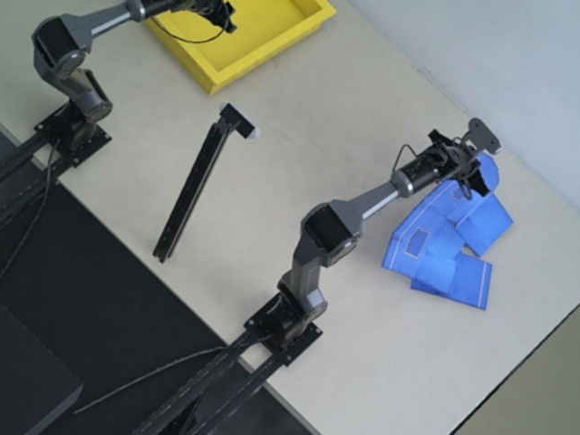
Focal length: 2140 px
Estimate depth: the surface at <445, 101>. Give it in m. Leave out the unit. 4.75
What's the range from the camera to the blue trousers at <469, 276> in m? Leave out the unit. 4.52
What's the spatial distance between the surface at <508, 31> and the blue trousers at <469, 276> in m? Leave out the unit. 0.53
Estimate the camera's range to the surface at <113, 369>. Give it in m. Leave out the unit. 4.19
